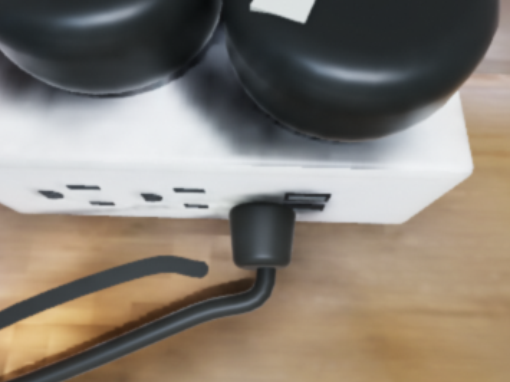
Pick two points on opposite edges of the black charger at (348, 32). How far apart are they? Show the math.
True size ≈ 5.3 cm
Edge pixels: (224, 32), (495, 32)
Size in the image = 495 − 224 = 271 px
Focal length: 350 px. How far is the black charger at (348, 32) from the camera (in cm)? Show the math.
Distance = focal length × true size ÷ size in the image = 350 × 5.3 ÷ 271 = 6.8 cm
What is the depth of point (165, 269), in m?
0.12
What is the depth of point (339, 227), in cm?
12.9
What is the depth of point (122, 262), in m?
0.12
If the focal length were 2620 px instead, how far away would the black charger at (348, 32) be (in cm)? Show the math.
Distance = focal length × true size ÷ size in the image = 2620 × 5.3 ÷ 271 = 51.2 cm
